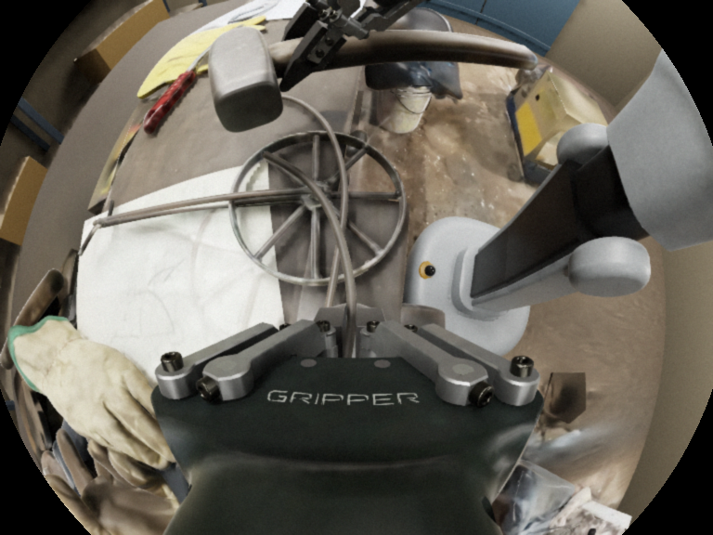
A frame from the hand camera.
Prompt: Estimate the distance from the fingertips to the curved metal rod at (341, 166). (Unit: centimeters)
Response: 12.8

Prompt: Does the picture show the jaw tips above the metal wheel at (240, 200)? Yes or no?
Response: No

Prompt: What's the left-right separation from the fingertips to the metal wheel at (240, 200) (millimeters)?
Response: 101 to the left

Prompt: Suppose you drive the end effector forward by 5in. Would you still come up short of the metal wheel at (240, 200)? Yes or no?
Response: No

